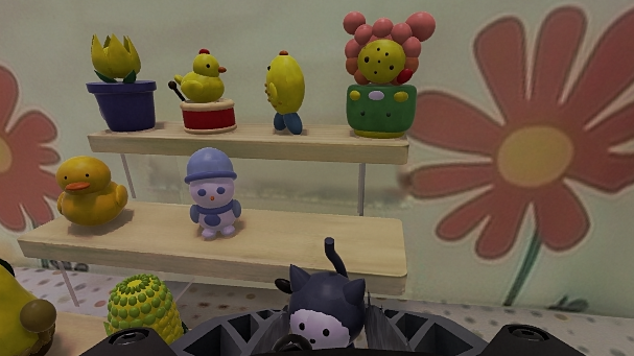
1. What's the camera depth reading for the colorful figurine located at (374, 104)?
17.6 cm.
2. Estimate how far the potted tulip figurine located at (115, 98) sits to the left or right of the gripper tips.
13.1 cm to the left.
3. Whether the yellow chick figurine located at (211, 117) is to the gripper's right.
No.
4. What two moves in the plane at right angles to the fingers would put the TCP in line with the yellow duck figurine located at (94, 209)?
11.9 cm to the left, then 2.8 cm up.
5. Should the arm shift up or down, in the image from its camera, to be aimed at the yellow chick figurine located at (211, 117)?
Up.
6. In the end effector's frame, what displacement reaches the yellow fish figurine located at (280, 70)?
2.6 cm to the left, then 10.6 cm up, then 6.6 cm forward.
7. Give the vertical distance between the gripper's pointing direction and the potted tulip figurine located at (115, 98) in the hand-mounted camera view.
9.5 cm up.
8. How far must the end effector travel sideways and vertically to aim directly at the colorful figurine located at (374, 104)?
2.6 cm to the right, then 8.5 cm up.
